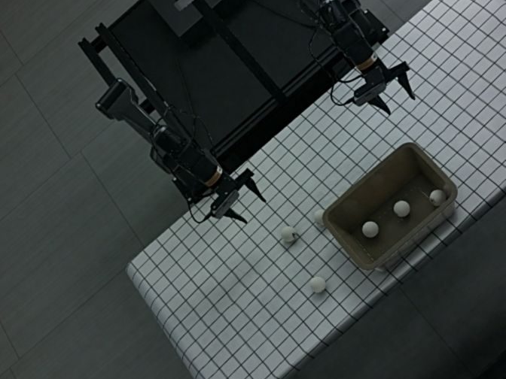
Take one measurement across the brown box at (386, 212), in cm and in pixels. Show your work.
Physical span ≈ 30.6 cm
Endpoints: (344, 249), (439, 167)
Span in the image = sqrt((439 - 344)^2 + (249 - 167)^2) = 125 px
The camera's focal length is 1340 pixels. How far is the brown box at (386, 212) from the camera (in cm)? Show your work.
Depth = focal length * physical span / span in the image = 1340 * 30.6 / 125 = 328.0 cm
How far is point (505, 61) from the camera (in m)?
3.41
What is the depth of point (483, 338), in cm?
392.0
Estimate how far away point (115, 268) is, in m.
4.74
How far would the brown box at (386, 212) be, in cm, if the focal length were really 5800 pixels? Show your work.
Depth = focal length * physical span / span in the image = 5800 * 30.6 / 125 = 1419.8 cm
